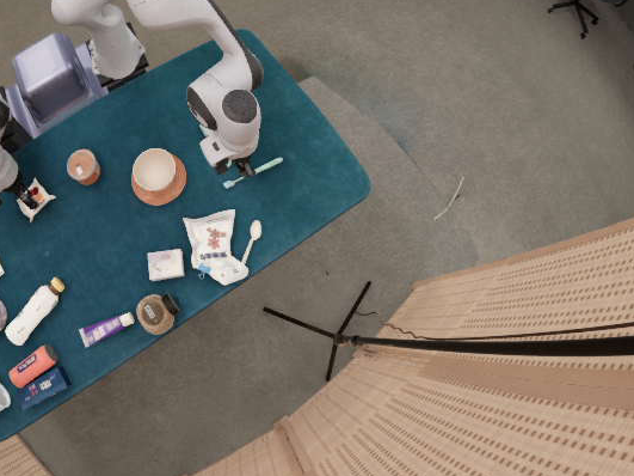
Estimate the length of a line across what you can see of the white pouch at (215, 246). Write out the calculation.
Actual size ≈ 19.0 cm
Edges: (209, 215), (223, 284)
Size in pixels = √((223 − 209)² + (284 − 215)²) = 70 px
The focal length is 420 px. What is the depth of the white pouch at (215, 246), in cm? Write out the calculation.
Distance from the camera = focal length × actual size / size in pixels = 420 × 19.0 / 70 = 114.0 cm
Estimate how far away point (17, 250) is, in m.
0.938
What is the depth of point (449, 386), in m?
0.890
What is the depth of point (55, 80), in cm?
110.6
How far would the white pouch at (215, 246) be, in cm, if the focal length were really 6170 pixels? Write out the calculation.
Distance from the camera = focal length × actual size / size in pixels = 6170 × 19.0 / 70 = 1674.7 cm
